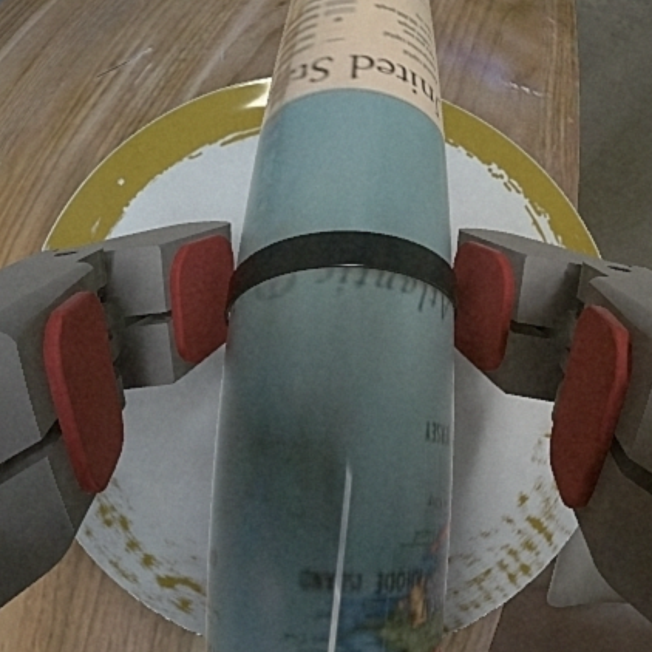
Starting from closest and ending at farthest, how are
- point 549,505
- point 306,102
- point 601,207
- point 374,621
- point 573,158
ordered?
point 374,621 < point 306,102 < point 549,505 < point 573,158 < point 601,207

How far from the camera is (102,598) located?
0.504 ft

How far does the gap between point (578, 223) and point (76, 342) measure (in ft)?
0.71

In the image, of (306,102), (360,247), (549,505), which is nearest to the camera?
(360,247)

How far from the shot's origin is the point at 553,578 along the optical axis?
1.263 ft

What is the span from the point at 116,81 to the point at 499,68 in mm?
230

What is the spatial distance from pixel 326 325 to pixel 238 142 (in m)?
0.15

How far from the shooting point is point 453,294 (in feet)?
0.39

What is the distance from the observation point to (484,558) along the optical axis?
0.16 metres

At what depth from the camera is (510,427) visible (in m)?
0.18

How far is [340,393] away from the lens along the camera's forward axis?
9.6cm

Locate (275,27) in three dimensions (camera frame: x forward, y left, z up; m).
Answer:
(0.257, 0.032, 0.189)

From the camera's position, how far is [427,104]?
0.434 ft

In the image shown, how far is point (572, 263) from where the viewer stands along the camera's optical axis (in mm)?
94

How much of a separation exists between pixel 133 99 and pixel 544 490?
0.932 feet

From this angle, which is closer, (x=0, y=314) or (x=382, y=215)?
(x=0, y=314)

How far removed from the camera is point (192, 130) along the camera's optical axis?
0.21 meters

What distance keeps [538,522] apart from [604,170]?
0.99m

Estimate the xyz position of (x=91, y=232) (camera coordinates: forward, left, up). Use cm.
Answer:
(19.5, 10.5, 4.5)

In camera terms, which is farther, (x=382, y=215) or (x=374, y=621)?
(x=382, y=215)

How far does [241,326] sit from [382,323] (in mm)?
34

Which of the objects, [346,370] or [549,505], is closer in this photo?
[346,370]

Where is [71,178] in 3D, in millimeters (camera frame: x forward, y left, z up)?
(215, 131, 80)
